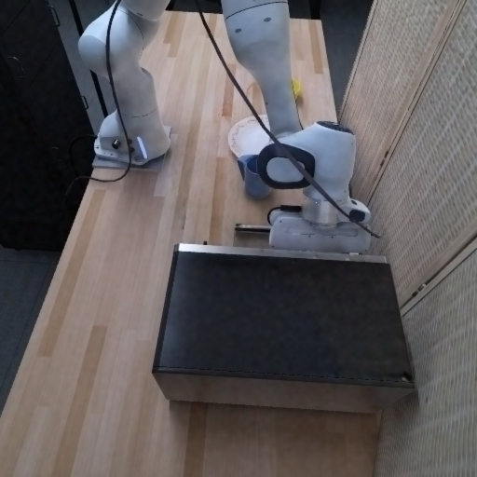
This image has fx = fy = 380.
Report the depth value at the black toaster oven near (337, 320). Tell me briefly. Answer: Roughly 25 inches.
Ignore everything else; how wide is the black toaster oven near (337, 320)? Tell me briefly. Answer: Around 16 inches across.
